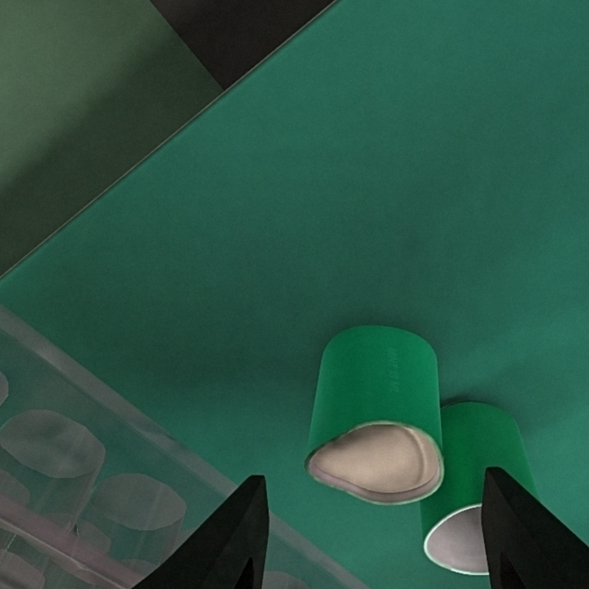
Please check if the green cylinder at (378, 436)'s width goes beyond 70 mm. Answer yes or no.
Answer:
No
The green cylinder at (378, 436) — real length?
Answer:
41 mm
